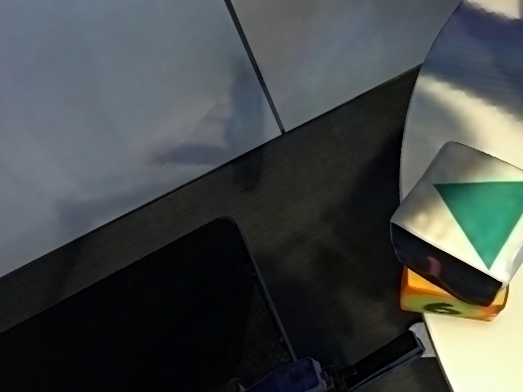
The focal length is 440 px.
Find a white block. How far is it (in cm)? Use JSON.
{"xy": [472, 214], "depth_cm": 27.7}
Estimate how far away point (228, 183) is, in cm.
141.7
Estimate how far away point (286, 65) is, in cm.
123.0
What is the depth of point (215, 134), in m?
1.32
